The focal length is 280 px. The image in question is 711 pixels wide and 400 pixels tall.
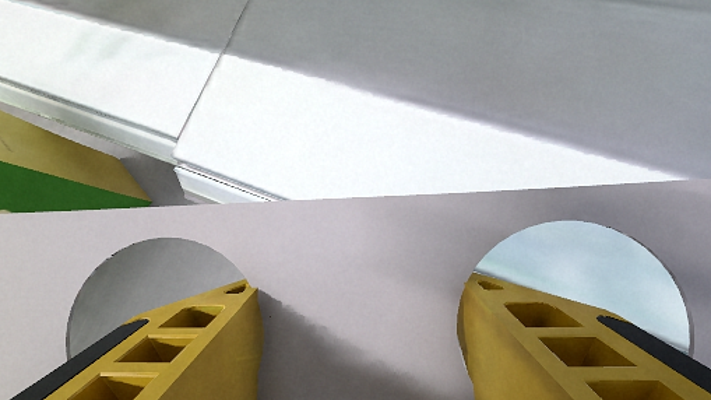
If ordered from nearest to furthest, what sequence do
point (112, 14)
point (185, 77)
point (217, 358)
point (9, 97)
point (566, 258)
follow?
1. point (217, 358)
2. point (566, 258)
3. point (185, 77)
4. point (112, 14)
5. point (9, 97)

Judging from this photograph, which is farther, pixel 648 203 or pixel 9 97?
pixel 9 97

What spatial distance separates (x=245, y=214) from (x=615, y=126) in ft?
0.723

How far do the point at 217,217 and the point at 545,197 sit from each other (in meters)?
0.095

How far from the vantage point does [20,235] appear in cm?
8.2

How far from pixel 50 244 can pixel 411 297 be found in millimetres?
112

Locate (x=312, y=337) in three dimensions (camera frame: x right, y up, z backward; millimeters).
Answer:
(-13, -39, -81)

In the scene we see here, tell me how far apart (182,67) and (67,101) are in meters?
0.110

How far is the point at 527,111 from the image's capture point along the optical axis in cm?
18.4

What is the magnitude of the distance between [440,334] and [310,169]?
0.447 feet

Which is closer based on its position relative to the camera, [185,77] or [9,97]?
[185,77]

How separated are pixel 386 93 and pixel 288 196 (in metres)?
0.101

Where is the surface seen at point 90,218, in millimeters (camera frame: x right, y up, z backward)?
(-83, -6, -82)

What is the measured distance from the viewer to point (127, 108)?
0.218m

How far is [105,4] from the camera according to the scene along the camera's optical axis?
24.2cm

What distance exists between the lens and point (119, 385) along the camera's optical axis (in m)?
0.050

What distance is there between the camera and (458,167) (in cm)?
18.1

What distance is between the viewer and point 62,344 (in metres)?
0.082

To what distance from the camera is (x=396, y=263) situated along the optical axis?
0.266 feet

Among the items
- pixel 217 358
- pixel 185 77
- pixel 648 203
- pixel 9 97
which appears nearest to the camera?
pixel 217 358

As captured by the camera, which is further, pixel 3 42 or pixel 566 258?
pixel 3 42

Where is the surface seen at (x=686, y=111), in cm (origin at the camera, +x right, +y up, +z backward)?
(19.8, 5.4, -17.5)

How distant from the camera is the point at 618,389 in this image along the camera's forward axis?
4.7 cm
